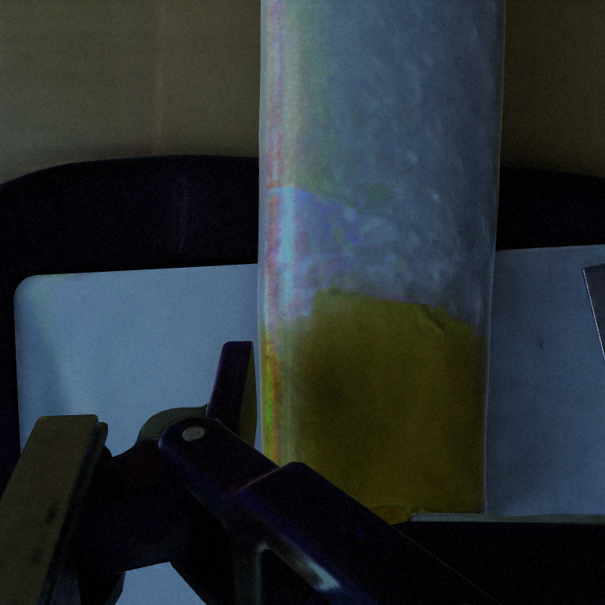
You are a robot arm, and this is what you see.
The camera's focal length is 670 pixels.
[INFO] finger alignment to the surface at <83, 101> (inches): left: 4.5; up: 2.1
[INFO] the surface at <228, 185> offset left or right of the gripper (inches): left: 2.2
[INFO] hand move to the surface at <419, 182> (inches): left: 0.0; up: 1.6; forward: 0.8
[INFO] the surface at <228, 185> range from camera (inches): 9.2
